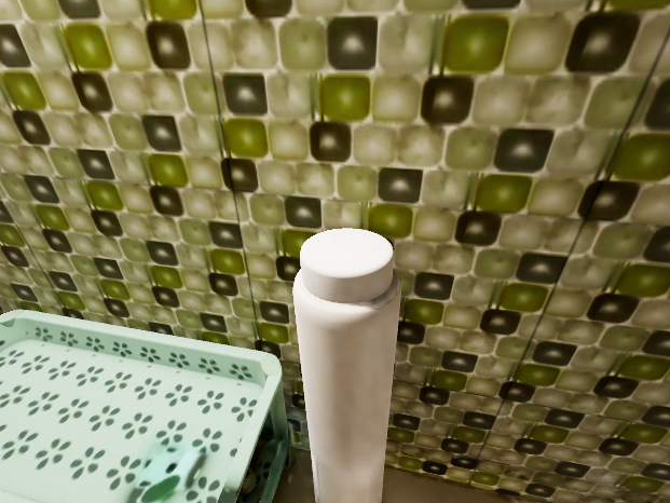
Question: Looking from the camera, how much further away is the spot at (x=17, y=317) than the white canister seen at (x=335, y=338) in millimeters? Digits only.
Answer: 183

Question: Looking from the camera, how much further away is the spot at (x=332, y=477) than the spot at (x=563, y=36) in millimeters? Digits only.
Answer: 140

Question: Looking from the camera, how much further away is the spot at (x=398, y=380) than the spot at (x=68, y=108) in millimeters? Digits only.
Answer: 82

